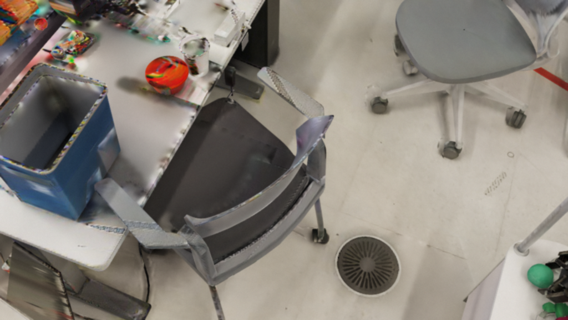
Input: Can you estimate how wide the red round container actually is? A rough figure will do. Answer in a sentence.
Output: The estimated width of the red round container is 13 cm.
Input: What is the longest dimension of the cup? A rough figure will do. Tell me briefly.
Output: End to end, the cup spans about 13 cm.
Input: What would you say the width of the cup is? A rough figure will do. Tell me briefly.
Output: Width-wise, the cup comes in at 8 cm.
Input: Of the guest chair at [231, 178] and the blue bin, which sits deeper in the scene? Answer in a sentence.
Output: Seen from the camera, of the guest chair at [231, 178] and the blue bin the further one is the guest chair.
